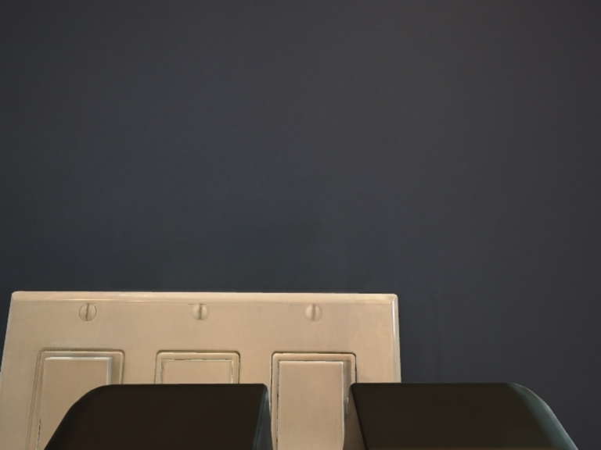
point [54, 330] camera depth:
18.8cm.
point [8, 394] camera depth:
18.3cm.
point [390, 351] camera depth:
18.4cm.
